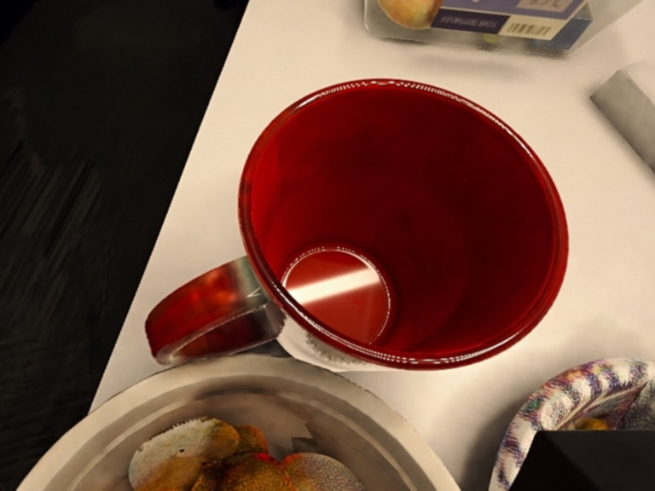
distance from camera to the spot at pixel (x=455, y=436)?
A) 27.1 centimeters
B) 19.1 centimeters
B) 19.1 centimeters

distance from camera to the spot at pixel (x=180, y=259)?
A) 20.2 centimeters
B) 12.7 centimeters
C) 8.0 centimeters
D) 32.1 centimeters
A) 20.2 centimeters

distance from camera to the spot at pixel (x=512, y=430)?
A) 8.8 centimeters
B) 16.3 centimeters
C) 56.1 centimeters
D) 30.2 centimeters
B) 16.3 centimeters

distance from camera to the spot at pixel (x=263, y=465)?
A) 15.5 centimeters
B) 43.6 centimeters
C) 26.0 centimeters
A) 15.5 centimeters

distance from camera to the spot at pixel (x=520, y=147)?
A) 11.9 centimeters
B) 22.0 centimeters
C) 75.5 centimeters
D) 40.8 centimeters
A) 11.9 centimeters

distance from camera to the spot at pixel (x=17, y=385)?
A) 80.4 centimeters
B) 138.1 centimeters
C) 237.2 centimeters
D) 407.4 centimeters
A) 80.4 centimeters

